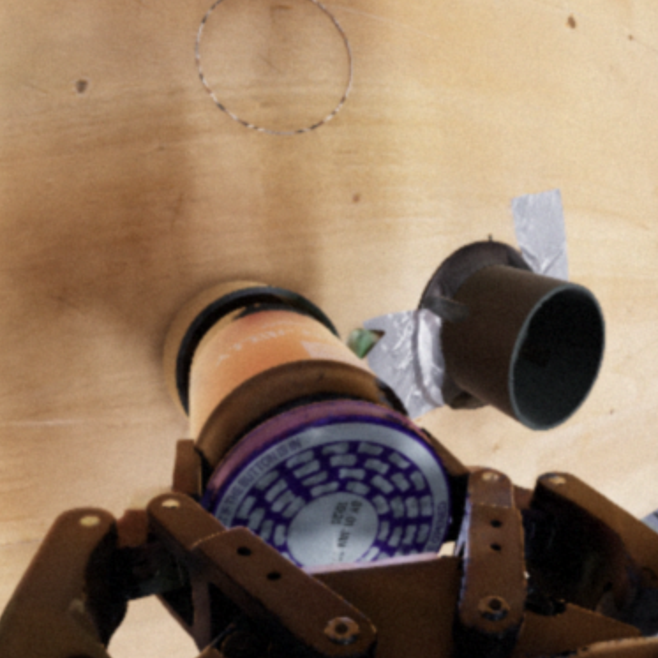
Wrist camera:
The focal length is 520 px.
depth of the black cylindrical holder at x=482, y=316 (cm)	26.6
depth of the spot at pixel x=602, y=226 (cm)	34.8
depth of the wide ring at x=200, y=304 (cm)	22.7
